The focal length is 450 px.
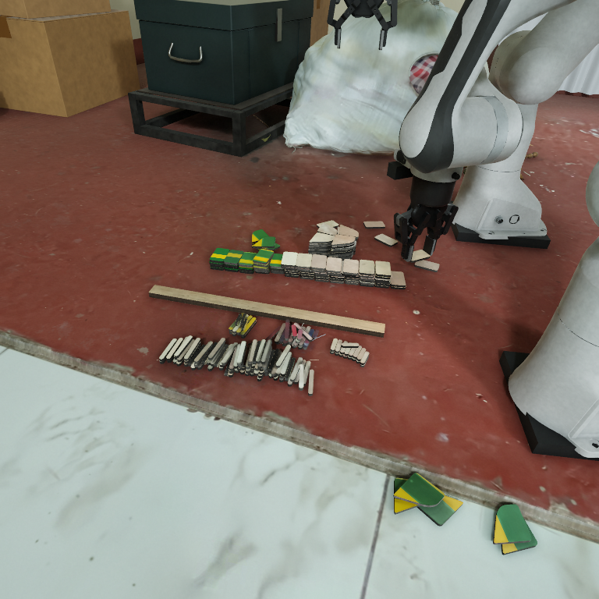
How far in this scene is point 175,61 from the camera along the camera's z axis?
137.9cm

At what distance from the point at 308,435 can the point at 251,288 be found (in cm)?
33.8

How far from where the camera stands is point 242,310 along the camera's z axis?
78.7cm

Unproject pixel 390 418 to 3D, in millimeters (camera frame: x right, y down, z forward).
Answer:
(125, 164, 623)

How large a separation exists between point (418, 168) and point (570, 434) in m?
0.41

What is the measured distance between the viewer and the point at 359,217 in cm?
111.1

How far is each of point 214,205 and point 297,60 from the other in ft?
2.80

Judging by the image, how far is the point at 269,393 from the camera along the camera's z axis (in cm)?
64.9

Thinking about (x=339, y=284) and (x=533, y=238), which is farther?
(x=533, y=238)

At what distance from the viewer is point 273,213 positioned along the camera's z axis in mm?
1106

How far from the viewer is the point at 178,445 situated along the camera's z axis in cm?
58.4

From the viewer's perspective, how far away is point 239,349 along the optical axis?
0.69 meters

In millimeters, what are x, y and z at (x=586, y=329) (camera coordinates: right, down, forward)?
(331, 35, 522)

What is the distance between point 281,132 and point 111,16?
850 mm

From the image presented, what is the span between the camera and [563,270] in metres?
0.96

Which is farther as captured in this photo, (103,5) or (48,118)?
(103,5)

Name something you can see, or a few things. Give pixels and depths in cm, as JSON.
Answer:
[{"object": "green yellow wedge", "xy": [427, 492], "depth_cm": 53.3}, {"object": "light wooden strip", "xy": [377, 327], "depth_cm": 76.1}]
